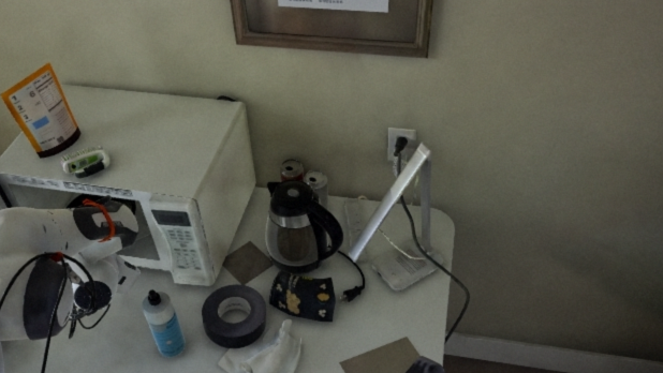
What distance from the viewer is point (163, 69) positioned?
162.9 centimetres

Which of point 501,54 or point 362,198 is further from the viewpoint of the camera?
point 362,198

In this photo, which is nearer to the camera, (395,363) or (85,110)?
(395,363)

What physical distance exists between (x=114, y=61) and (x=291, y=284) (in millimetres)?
750

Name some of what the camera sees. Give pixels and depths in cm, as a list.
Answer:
- dark tape roll (252, 327): 143.9 cm
- glass electric kettle (294, 245): 153.2 cm
- scrubbing brush (76, 161): 143.7 cm
- white desk lamp (384, 206): 143.0 cm
- blue bottle (170, 346): 141.4 cm

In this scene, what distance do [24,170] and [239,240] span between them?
56.3 cm

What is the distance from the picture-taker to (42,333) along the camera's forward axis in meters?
0.832

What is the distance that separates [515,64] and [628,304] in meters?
0.942

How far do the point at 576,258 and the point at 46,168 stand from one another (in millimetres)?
1453

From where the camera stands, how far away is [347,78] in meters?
1.545

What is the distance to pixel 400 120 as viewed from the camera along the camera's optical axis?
5.262 ft

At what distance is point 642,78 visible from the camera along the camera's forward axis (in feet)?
4.606

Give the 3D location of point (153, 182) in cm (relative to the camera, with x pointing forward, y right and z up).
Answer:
(142.4, -40.6, 0.9)

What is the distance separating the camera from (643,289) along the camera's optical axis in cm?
187.2

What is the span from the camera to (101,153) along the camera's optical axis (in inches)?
57.86

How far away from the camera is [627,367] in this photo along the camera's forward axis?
6.966ft

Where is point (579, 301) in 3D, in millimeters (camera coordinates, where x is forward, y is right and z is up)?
(1961, 770, -358)

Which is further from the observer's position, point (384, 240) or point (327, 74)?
point (384, 240)
